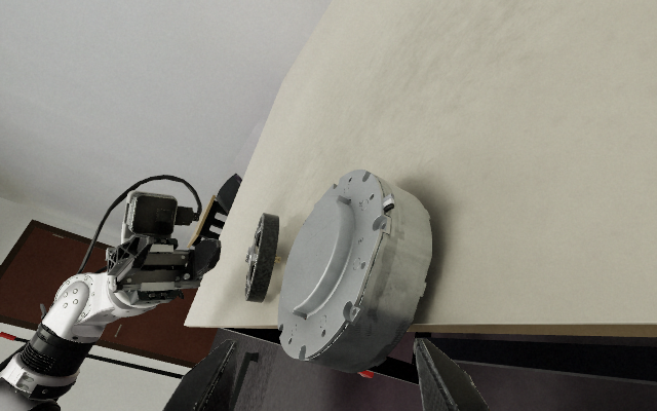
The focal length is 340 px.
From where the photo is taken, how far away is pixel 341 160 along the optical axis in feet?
1.009

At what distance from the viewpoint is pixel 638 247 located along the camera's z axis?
8.6cm

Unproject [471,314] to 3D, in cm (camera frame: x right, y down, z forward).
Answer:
(5.0, 3.8, 12.1)

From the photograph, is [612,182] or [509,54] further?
[509,54]

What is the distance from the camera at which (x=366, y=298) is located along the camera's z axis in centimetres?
12.8

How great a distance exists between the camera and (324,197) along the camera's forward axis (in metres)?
0.178

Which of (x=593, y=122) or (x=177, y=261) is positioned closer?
(x=593, y=122)

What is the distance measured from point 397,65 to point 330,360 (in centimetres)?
23.4

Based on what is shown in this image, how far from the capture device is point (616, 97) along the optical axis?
10.7 centimetres

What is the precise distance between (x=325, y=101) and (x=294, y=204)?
16.0 centimetres

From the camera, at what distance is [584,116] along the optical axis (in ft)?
0.375

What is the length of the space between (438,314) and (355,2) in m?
0.570

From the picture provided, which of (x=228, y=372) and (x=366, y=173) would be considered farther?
(x=366, y=173)

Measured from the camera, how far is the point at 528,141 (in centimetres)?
13.1

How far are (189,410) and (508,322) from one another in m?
0.093

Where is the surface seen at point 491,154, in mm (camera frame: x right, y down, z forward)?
(69, -21, 145)

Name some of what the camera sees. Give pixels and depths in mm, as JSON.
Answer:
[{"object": "motor housing", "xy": [355, 272], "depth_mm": 134}, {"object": "silver spoked rotor", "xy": [256, 291], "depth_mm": 303}]

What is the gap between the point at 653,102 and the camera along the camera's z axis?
97mm
